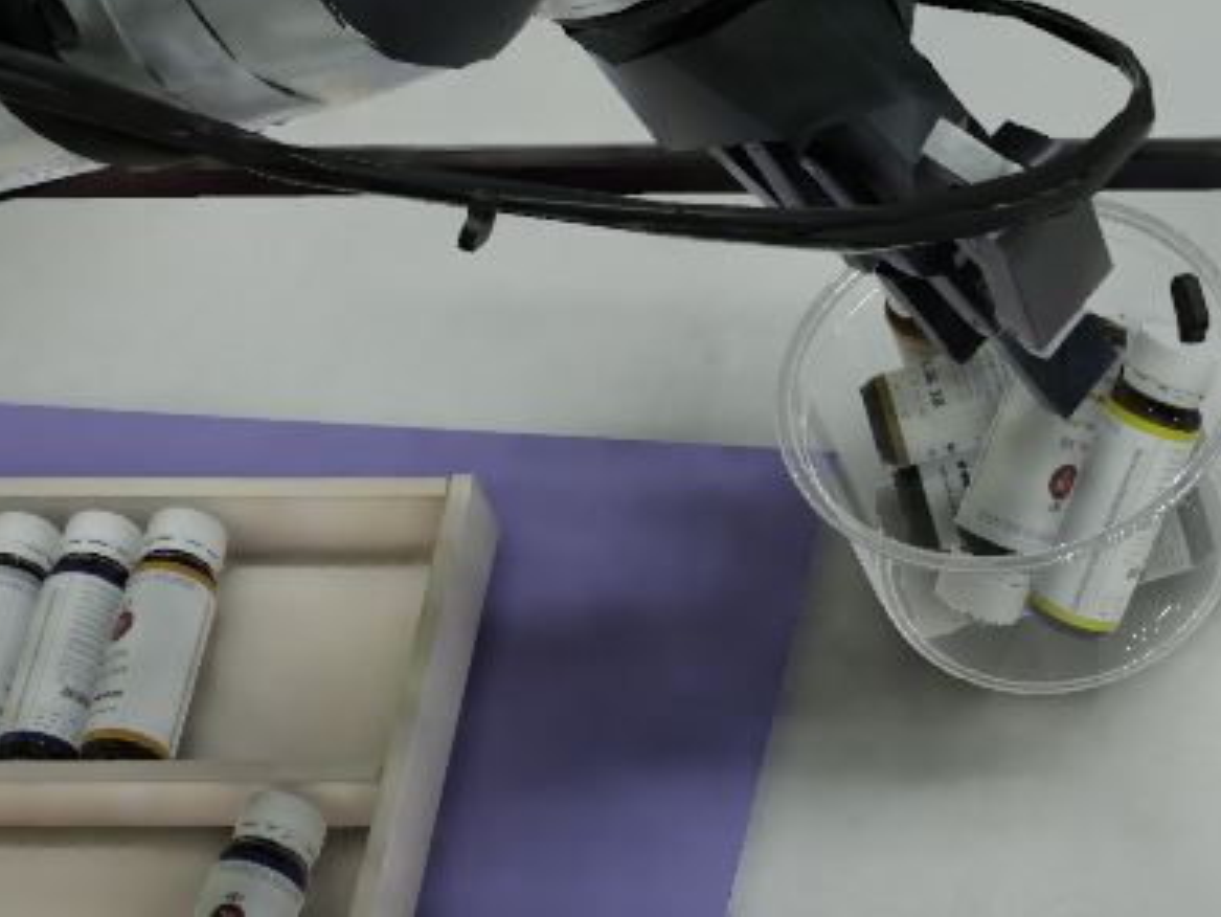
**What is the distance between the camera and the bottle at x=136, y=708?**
Roughly 39.5 inches.

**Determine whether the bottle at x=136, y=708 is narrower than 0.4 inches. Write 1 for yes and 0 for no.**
0

